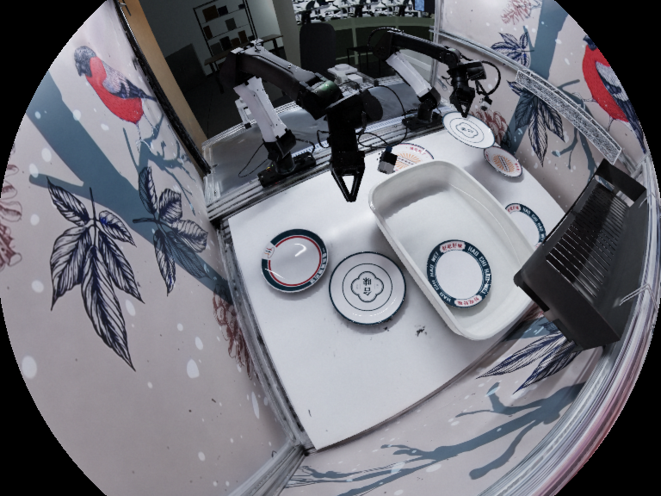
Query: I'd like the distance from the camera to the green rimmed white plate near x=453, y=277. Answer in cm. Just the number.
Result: 50.3
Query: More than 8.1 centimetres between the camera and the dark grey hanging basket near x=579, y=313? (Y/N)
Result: Y.
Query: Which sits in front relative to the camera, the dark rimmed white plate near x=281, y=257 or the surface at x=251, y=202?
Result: dark rimmed white plate near x=281, y=257
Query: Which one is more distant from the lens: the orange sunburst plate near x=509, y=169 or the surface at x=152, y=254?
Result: orange sunburst plate near x=509, y=169
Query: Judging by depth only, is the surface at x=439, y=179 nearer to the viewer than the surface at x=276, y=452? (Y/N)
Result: N.
